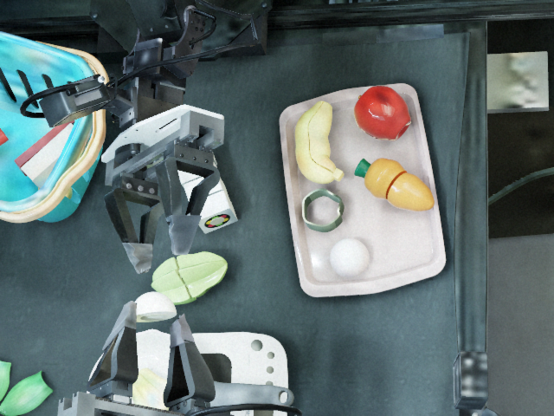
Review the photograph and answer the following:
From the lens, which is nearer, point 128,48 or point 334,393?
point 334,393

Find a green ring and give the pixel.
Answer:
(317, 195)

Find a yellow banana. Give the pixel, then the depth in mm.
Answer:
[319,123], 1477 mm

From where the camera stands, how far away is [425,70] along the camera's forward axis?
1.51 meters

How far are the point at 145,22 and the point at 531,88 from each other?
597mm

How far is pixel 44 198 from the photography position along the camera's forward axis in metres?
1.41

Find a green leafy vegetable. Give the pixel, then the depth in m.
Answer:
(17, 396), 1.459 m

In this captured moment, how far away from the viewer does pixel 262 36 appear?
1.53 meters

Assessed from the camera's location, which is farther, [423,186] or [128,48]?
[128,48]

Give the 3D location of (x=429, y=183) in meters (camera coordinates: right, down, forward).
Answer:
(0.156, -0.025, 1.453)

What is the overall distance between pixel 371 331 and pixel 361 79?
0.28 meters

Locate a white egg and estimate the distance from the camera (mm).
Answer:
(355,258), 1426 mm

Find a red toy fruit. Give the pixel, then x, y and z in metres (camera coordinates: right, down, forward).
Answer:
(372,107), at (0.097, -0.103, 1.448)

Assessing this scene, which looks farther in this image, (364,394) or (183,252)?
(364,394)

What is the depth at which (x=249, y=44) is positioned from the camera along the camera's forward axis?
123.2 centimetres

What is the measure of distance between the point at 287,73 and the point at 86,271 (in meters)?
0.30

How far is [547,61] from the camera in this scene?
5.629 feet

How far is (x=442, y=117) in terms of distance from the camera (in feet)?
4.89

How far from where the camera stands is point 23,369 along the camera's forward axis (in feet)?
4.86

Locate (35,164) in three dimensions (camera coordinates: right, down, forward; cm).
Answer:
(-25.7, -4.6, 151.1)

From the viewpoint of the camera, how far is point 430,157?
4.844 ft

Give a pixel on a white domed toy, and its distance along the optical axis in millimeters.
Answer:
[152, 301], 1196 millimeters

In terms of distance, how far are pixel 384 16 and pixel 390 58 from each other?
0.05 meters
